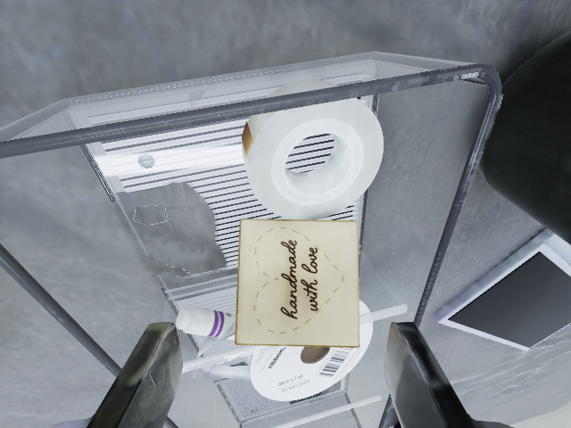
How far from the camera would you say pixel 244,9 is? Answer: 9.7 centimeters
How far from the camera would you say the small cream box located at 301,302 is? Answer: 12.1 centimeters
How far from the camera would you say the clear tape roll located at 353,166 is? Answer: 11.6 centimeters
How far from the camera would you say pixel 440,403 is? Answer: 6.4 centimeters
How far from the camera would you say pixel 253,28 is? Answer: 10.1 centimeters
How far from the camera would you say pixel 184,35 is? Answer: 9.6 centimeters
